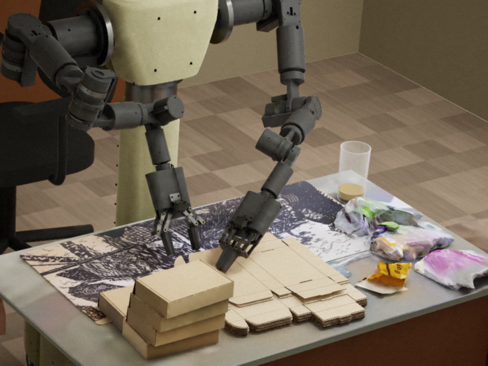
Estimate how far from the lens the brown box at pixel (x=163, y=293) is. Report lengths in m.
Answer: around 4.06 m
